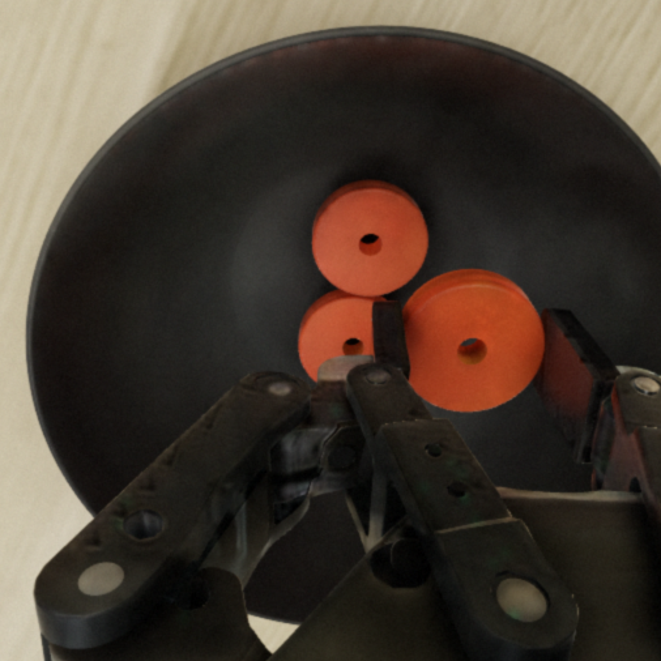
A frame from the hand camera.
From the camera's viewpoint, the farther of point (361, 382) and point (503, 105) is point (503, 105).
From the camera's viewpoint, the farther of point (534, 439) and point (563, 184) is point (534, 439).
From the camera's viewpoint, the farther of point (613, 316) and point (554, 311) is point (613, 316).
The 3D distance between point (554, 311) and point (618, 350) comes to 51 millimetres.
Point (618, 350) appears at a camera distance of 199 millimetres.
A string stretched from point (503, 105) to point (613, 316) would measure 74 millimetres.
The distance of point (534, 439) from point (563, 184) is about 87 millimetres.
